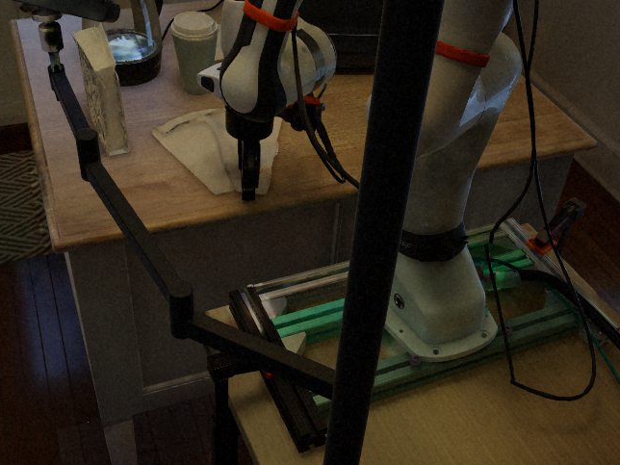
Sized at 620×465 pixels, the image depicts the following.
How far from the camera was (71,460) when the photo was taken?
1933 mm

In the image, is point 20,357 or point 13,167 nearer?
point 20,357

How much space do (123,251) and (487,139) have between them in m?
0.634

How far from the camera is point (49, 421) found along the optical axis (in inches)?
79.25

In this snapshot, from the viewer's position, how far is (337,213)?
1.427 m

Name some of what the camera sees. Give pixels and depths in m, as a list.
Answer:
- napkin holder (105, 74): 1.285 m
- green cup (194, 63): 1.490 m

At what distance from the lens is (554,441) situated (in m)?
1.039

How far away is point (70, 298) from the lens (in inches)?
91.97

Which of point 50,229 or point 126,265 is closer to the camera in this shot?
point 50,229

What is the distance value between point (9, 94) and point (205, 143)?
5.508 ft

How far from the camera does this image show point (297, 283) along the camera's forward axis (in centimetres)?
119.0

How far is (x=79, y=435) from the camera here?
1987mm

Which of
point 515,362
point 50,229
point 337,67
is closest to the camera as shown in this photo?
point 515,362

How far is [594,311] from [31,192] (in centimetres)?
209.1

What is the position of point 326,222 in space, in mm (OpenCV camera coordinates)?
(31, -18, 1443)

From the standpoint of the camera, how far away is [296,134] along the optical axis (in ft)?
4.816

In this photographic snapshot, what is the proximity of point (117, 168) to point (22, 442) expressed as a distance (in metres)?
0.962

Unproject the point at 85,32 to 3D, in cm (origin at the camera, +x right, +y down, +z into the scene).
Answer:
(-39.4, -35.1, 135.6)
